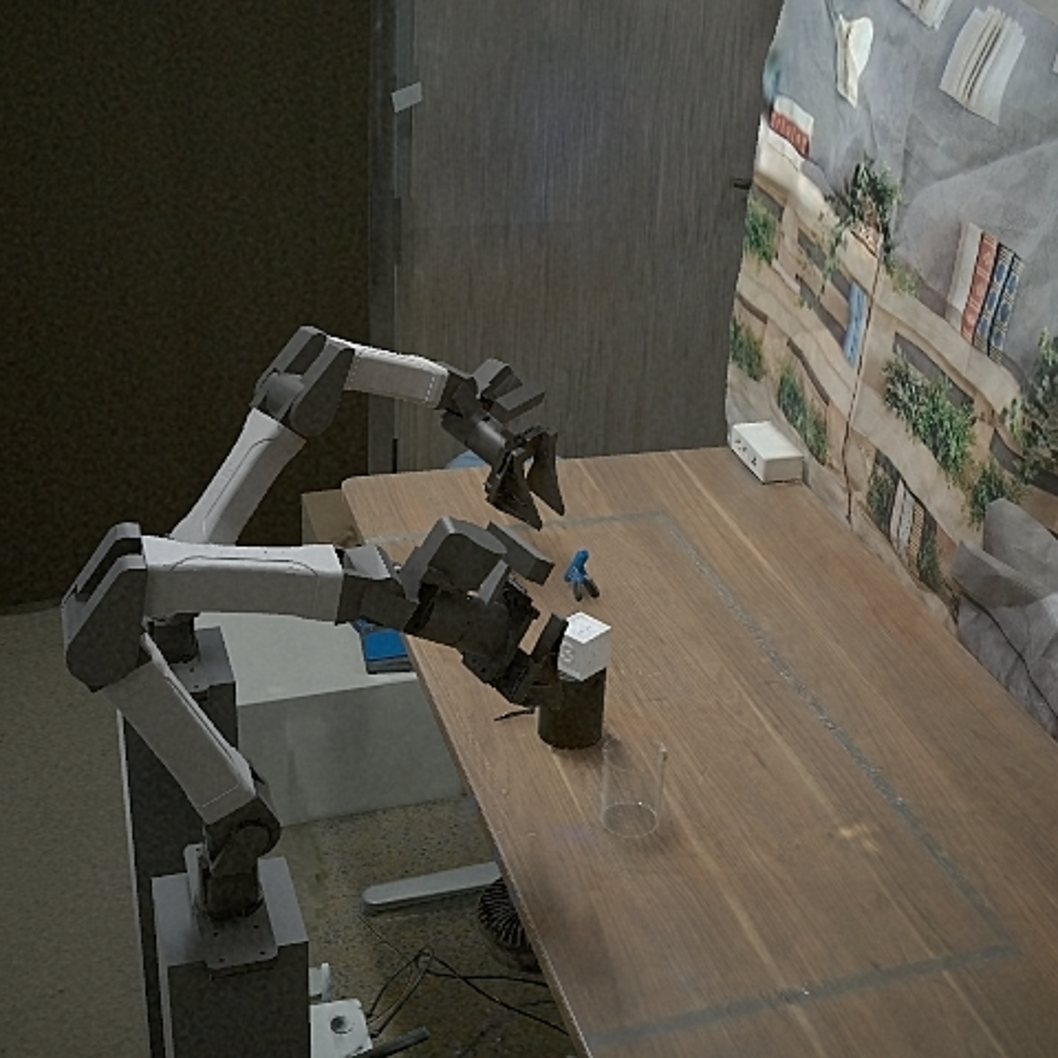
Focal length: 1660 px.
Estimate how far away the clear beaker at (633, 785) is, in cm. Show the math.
True size ≈ 11.6 cm
Opposite edges: (631, 837), (635, 734)
Size in pixels = √((635 − 631)² + (837 − 734)²) = 103 px
Distance from the camera = focal length × true size ÷ size in pixels = 1660 × 11.6 ÷ 103 = 187.0 cm
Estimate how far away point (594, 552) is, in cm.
248.1
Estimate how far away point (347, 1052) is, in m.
2.248
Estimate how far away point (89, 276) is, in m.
3.551
